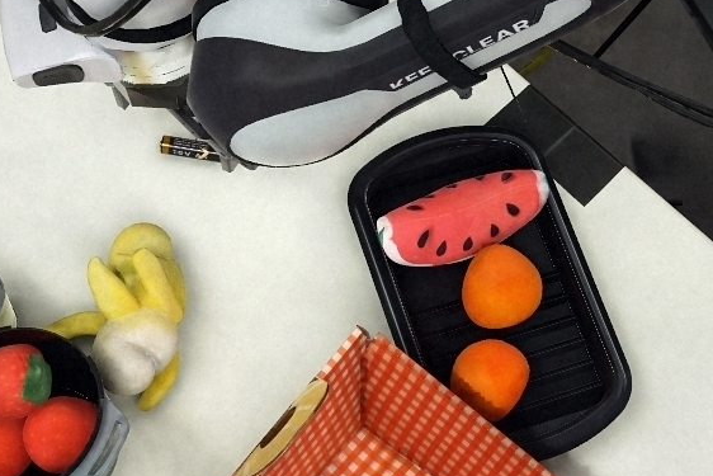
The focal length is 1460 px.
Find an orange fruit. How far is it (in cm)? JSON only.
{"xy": [484, 376], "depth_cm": 100.4}
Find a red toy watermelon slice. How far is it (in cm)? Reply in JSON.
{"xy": [481, 224], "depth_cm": 105.5}
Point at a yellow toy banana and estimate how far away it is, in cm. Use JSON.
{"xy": [123, 321], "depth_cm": 98.9}
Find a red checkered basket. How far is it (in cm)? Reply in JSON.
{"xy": [401, 474], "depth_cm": 101.2}
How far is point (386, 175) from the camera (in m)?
1.087
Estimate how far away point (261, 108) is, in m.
0.740
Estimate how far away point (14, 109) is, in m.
1.106
